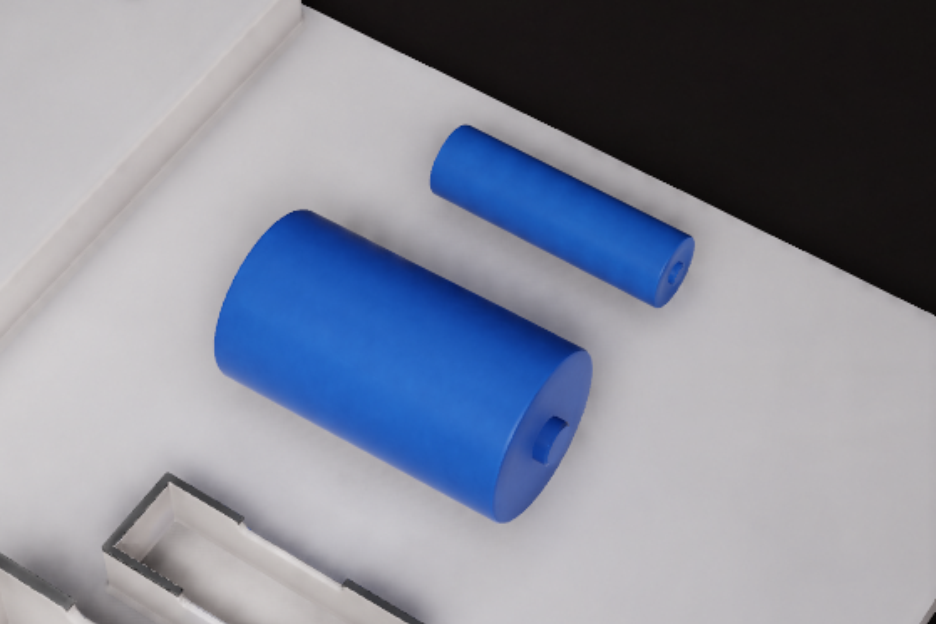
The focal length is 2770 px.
[request] Looking at the large blue battery located at 426,340, how wide is it?
[reply] 0.033 metres
[request] How long is the thin blue battery located at 516,186?
[reply] 0.052 metres
[request] What's the actual width across the thin blue battery located at 516,186?
[reply] 0.015 metres
[request] The large blue battery located at 426,340: how long?
[reply] 0.064 metres
